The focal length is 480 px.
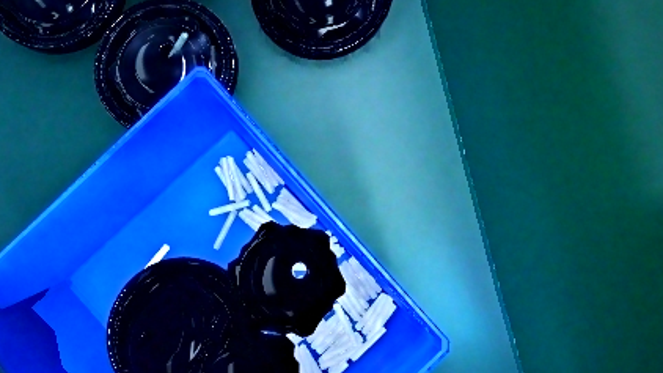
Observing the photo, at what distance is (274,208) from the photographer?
21.0 cm

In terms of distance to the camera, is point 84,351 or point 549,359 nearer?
point 84,351

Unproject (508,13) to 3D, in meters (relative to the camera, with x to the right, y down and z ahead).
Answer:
(0.086, -0.084, 0.249)

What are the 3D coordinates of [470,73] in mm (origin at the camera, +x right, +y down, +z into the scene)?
(67, -55, 246)

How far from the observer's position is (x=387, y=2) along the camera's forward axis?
210 millimetres

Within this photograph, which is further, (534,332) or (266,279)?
(534,332)

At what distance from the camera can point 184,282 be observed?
0.620ft

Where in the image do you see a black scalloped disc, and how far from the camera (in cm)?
(269, 247), 18.8 cm

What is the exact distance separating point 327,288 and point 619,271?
5.79 inches

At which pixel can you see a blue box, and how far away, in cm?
(175, 164), 19.5 cm

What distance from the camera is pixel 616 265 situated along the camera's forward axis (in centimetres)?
23.9

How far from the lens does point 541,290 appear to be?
0.779 feet

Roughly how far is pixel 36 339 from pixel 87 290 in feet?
0.099

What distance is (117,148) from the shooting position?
147mm

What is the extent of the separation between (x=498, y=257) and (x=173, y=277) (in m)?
0.154

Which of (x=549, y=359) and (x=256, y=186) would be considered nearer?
(x=256, y=186)

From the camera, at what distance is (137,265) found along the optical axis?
207mm

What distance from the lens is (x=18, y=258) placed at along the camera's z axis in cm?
15.1

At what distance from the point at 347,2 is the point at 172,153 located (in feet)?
0.317
